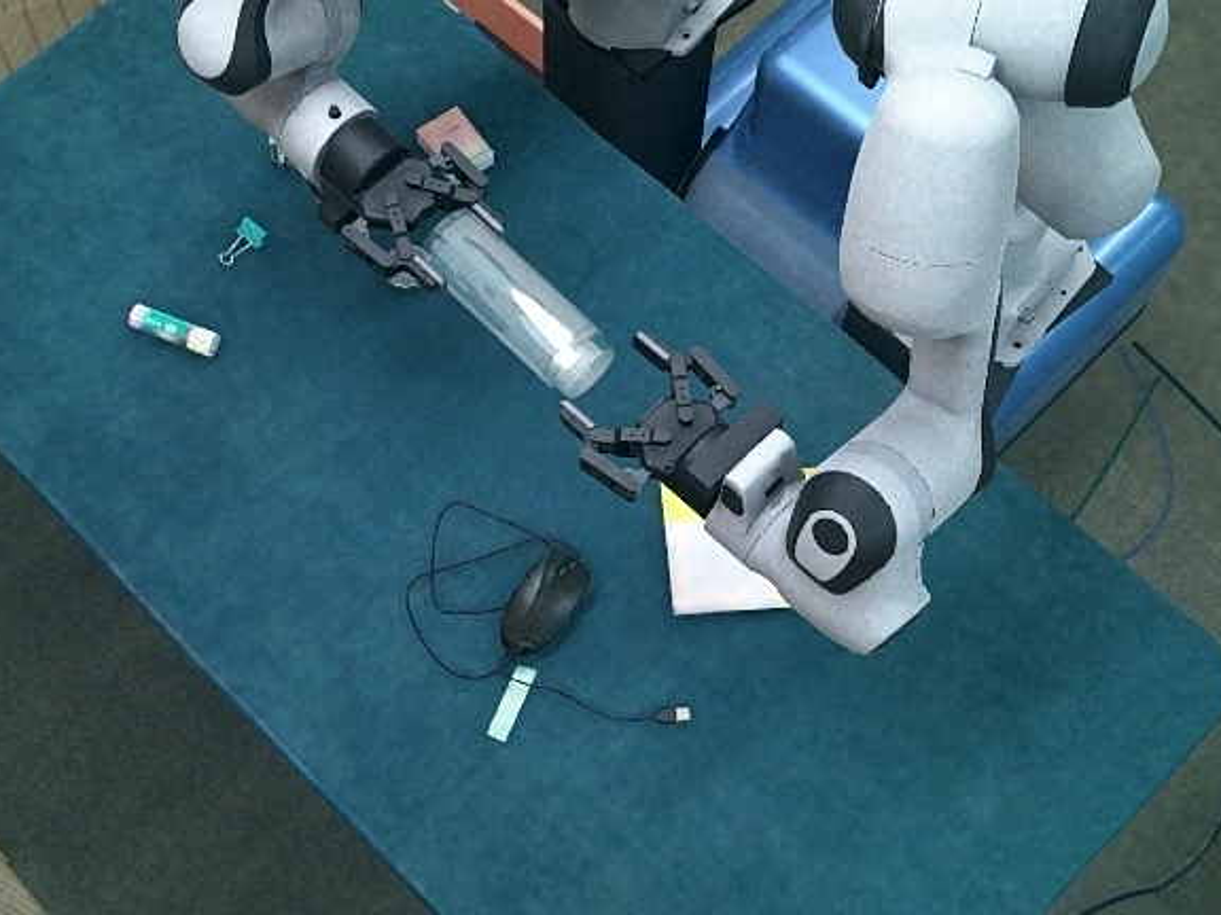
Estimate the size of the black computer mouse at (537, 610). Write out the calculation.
True size ≈ 11.0 cm
Opposite edges: (508, 652), (574, 559)
Size in the image = √((574 - 508)² + (652 - 559)²) = 114 px
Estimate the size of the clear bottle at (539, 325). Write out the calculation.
True size ≈ 19.8 cm
Opposite edges: (434, 228), (597, 379)
Size in the image = √((597 - 434)² + (379 - 228)²) = 222 px
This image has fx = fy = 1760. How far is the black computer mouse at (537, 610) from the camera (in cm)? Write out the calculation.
Distance = focal length · true size / size in the image = 1760 · 11.0 / 114 = 169.8 cm
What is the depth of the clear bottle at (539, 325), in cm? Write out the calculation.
Distance = focal length · true size / size in the image = 1760 · 19.8 / 222 = 157.0 cm
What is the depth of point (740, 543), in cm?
144.8
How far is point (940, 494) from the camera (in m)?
1.364
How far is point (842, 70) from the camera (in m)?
1.893
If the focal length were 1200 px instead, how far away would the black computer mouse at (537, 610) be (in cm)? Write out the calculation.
Distance = focal length · true size / size in the image = 1200 · 11.0 / 114 = 115.8 cm
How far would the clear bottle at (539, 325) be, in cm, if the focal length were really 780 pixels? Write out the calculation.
Distance = focal length · true size / size in the image = 780 · 19.8 / 222 = 69.6 cm
